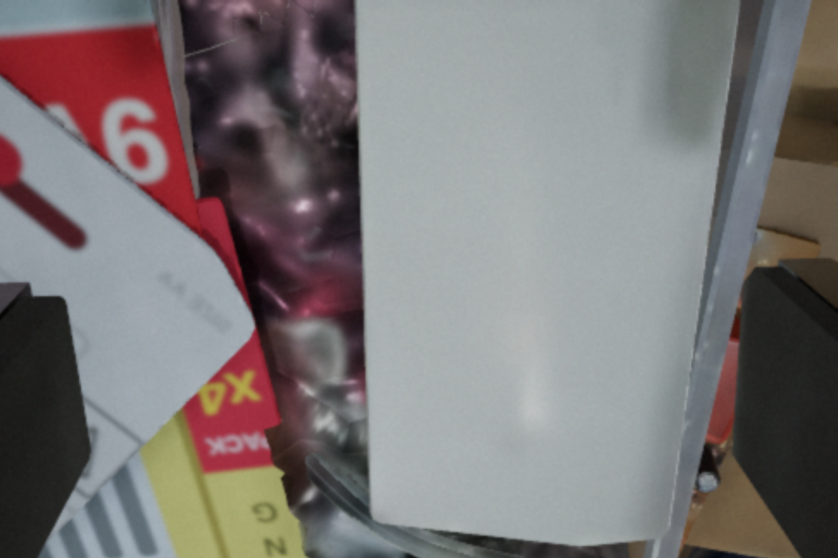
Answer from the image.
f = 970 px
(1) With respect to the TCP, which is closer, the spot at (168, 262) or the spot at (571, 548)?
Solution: spot at (168, 262)
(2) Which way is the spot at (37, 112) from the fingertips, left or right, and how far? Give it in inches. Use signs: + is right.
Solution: -1.7
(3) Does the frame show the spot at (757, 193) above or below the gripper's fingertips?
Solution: above
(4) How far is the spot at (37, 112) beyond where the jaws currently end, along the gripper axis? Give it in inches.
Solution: 2.1
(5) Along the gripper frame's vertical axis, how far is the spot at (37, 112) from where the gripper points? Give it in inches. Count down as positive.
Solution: -0.4
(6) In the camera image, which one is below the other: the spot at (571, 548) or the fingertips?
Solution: the spot at (571, 548)
